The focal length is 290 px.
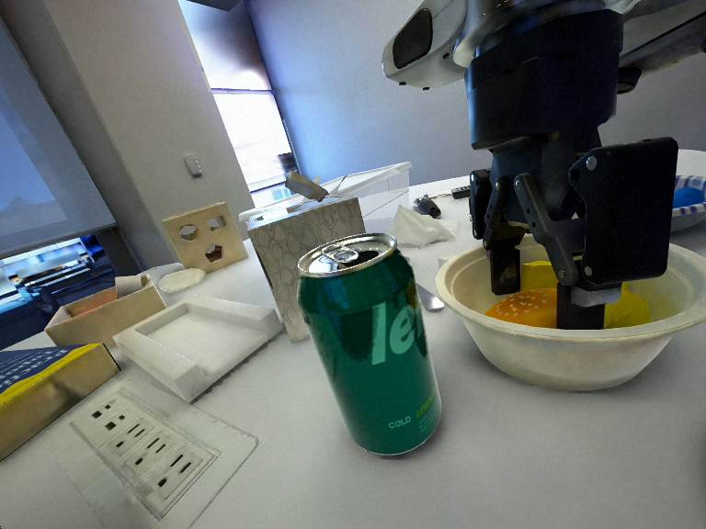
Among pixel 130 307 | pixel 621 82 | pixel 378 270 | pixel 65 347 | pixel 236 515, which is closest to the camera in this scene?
pixel 378 270

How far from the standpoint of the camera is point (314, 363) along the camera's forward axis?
0.875 ft

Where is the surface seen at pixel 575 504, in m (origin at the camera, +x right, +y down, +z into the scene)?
(0.099, 0.107, 0.128)

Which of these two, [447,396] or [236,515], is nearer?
[236,515]

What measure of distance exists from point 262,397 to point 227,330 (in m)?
0.133

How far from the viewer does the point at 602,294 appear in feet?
0.458

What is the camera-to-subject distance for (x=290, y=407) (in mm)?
224

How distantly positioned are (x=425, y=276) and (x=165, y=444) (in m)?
0.307

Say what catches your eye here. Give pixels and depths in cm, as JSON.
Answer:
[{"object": "wooden shape sorter cube", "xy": [229, 242], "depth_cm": 68.1}, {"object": "green drink can", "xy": [362, 276], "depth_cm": 12.8}, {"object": "tissue", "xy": [305, 190], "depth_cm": 29.8}, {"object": "white tray", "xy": [169, 344], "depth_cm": 35.4}]

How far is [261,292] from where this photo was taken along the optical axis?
0.471 metres

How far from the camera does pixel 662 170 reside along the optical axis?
4.43 inches

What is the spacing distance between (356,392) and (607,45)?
206 mm

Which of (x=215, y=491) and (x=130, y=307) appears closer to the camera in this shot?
(x=215, y=491)

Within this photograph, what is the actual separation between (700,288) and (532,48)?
0.153 metres

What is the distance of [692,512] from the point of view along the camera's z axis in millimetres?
116

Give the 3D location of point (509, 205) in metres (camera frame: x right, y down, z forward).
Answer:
(0.107, -0.040, 0.194)

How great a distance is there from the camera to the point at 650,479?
12.9 cm

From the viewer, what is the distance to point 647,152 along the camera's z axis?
0.111m
